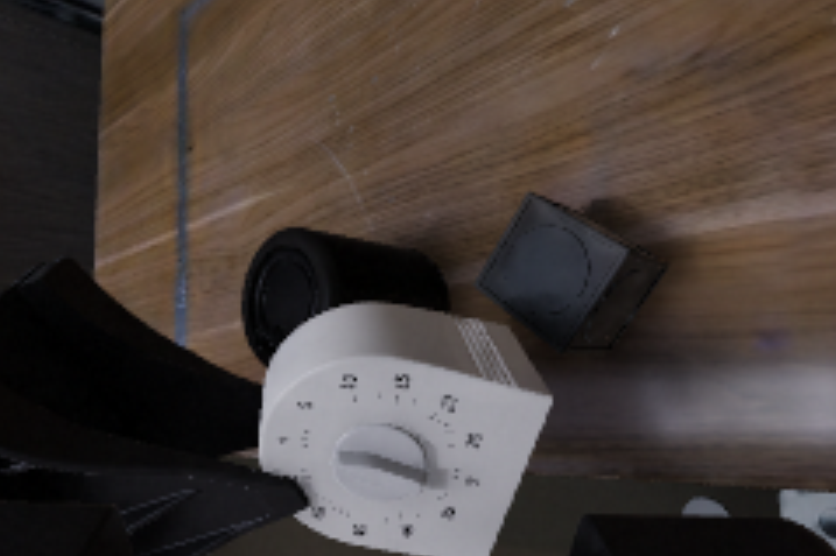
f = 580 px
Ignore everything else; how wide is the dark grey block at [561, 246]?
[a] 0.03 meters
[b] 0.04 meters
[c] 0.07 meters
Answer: c
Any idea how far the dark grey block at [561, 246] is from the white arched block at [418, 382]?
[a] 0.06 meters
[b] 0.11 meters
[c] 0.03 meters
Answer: b
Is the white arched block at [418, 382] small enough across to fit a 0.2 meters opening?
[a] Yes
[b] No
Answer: a
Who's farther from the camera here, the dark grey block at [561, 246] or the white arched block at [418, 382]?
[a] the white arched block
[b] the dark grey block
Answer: b
